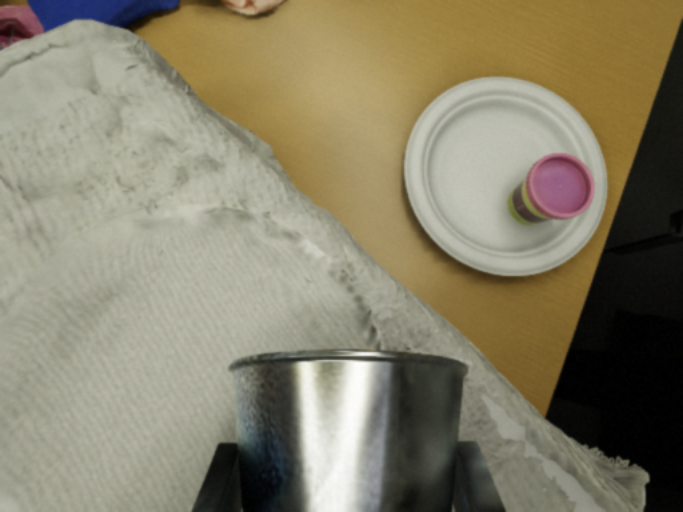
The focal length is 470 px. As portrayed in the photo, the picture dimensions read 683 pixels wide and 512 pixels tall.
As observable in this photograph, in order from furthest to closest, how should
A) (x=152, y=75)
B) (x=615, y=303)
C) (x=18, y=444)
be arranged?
(x=615, y=303), (x=152, y=75), (x=18, y=444)

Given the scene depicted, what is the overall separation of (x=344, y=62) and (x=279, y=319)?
0.282m

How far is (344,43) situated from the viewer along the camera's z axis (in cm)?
41.7

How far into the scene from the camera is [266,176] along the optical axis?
0.734 feet

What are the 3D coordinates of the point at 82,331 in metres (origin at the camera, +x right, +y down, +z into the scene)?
(-0.118, 0.034, 0.211)

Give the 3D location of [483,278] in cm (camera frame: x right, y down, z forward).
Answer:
(12.0, 1.9, 39.2)

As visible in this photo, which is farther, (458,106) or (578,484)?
(458,106)

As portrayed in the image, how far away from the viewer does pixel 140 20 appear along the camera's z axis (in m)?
0.407

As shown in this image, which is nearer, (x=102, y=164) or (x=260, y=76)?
(x=102, y=164)

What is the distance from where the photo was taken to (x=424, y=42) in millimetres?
424

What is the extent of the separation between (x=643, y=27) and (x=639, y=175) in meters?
0.927

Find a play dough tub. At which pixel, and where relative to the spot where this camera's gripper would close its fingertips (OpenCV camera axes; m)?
(528, 215), offset (0.149, -0.099, 0.219)

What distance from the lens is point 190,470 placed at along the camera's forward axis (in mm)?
209

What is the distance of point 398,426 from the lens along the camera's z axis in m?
0.122

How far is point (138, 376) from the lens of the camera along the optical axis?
21.3 centimetres

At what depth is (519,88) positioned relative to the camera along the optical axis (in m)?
0.402

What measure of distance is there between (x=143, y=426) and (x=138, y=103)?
0.486 feet

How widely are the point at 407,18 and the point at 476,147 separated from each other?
5.39 inches
